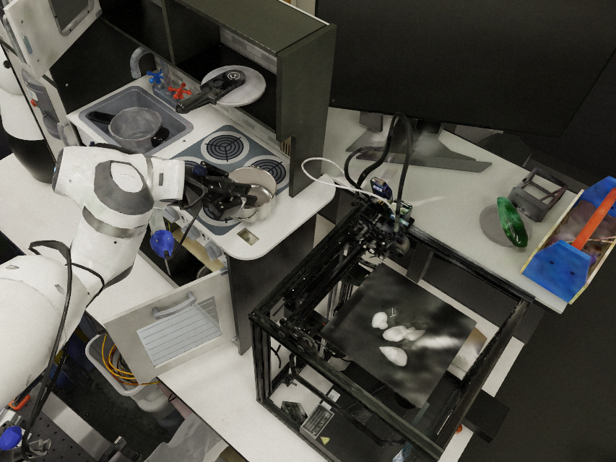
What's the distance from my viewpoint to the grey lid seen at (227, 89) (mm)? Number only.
969

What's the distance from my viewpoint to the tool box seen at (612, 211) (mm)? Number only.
1113

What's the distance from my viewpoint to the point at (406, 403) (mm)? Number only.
985

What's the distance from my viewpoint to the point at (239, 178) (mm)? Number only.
1101

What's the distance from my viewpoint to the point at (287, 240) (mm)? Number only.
1213

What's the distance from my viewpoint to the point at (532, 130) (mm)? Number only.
1232

